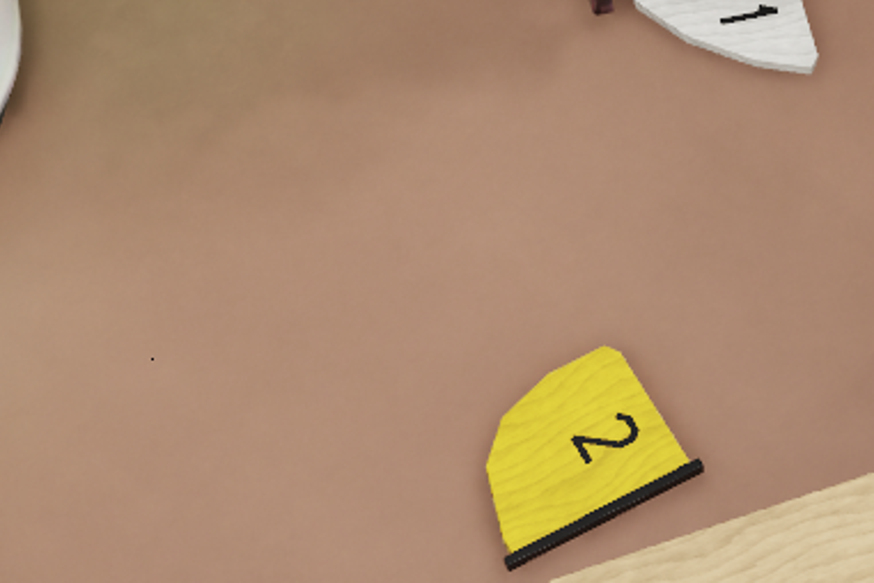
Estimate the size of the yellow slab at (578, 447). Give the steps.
Real span ≈ 6.5 cm
Edges: (491, 492), (655, 408)
Span in pixels = √((655 - 491)² + (492 - 408)²) = 184 px
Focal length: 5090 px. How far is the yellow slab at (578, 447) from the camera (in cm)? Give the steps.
Distance = focal length · real span / span in pixels = 5090 · 6.5 / 184 = 179.8 cm
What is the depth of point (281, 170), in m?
1.85
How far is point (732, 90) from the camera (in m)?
1.86
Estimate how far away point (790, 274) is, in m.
1.82
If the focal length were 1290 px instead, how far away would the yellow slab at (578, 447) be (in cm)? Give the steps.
Distance = focal length · real span / span in pixels = 1290 · 6.5 / 184 = 45.6 cm
